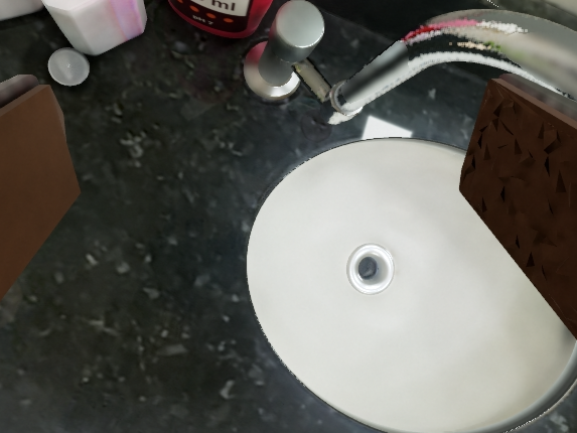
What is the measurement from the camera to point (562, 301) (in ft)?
0.206

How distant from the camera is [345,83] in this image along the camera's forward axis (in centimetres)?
24.8

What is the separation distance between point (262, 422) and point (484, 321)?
29.1 centimetres

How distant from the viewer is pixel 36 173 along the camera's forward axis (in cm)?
7.3

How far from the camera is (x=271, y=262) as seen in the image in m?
0.433

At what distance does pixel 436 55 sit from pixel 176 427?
11.74 inches

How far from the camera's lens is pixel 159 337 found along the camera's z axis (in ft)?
1.005

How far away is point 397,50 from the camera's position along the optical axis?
19.1 cm

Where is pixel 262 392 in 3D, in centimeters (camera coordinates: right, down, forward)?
(-2.1, 13.5, 32.2)

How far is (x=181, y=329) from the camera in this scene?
1.017 feet

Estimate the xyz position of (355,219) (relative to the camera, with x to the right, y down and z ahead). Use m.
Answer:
(0.077, 0.002, 0.477)

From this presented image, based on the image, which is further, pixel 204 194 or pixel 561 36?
pixel 204 194

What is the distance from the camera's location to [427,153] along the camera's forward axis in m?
0.408

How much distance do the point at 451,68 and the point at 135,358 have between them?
0.354m

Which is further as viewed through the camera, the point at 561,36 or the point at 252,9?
the point at 252,9

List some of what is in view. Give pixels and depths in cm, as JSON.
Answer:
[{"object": "white soap dispenser", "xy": [116, 17], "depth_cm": 26.6}, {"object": "small round disc", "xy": [74, 60], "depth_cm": 28.9}, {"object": "chrome tap knob", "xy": [302, 34], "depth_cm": 24.7}]

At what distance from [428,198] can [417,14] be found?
0.217 meters

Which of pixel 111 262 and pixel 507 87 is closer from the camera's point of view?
pixel 507 87
